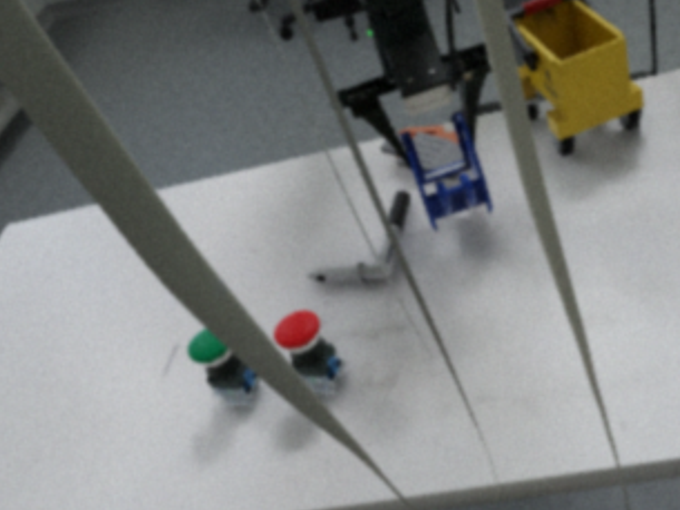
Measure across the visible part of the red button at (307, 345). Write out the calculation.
Actual size ≈ 7.6 cm
Edge pixels: (287, 316), (335, 385)
Apparent size = sqrt((335 - 287)^2 + (385 - 316)^2) = 84 px
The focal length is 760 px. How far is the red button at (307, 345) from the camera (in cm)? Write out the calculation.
Distance from the camera = focal length * actual size / apparent size = 760 * 7.6 / 84 = 68.8 cm
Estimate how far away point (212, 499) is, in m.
0.63
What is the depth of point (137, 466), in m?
0.68
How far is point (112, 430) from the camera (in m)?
0.72
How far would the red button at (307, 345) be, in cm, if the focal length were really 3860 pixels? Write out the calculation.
Distance from the camera = focal length * actual size / apparent size = 3860 * 7.6 / 84 = 349.2 cm
